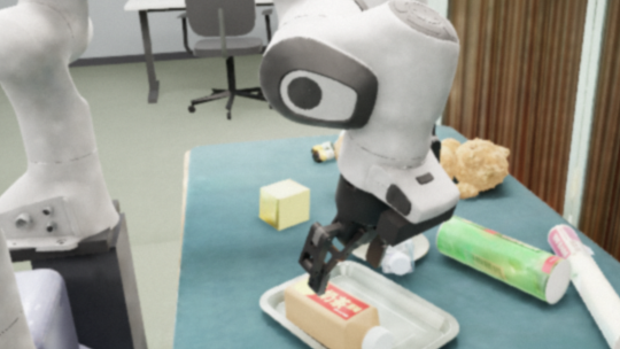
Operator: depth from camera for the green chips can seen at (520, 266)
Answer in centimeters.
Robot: 84.9
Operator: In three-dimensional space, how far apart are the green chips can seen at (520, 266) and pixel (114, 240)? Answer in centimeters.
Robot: 68.4
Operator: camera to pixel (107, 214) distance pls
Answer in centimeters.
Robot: 109.0
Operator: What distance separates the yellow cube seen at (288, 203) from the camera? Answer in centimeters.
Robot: 108.8
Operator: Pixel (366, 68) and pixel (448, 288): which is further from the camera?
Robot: pixel (448, 288)
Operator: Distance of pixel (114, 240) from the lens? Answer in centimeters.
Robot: 109.1
